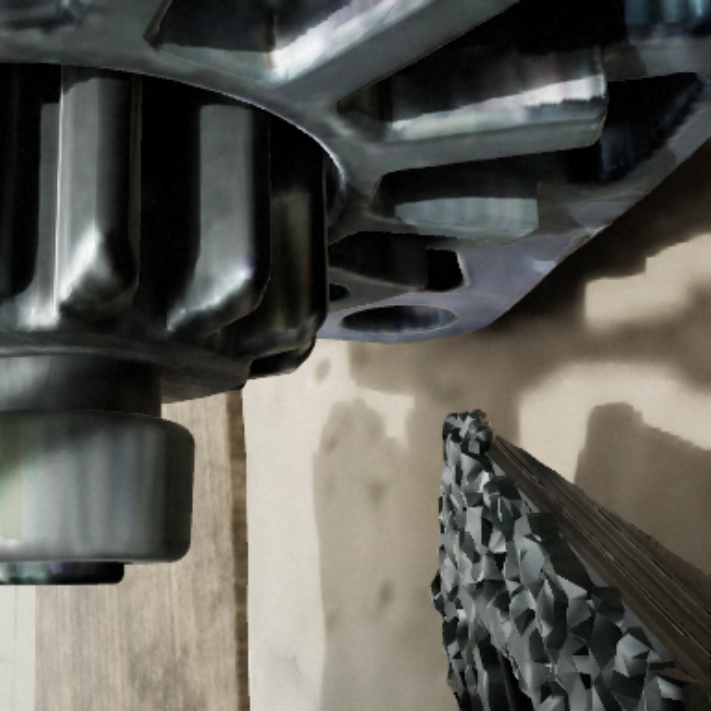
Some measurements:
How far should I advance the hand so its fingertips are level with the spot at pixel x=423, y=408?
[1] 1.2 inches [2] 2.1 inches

2

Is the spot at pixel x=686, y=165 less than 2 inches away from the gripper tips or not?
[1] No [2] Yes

1

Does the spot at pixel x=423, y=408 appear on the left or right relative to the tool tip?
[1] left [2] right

2

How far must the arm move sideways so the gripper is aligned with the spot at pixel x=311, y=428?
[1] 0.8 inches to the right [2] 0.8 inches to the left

1

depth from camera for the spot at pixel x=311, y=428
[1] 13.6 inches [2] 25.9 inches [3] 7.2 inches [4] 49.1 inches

3

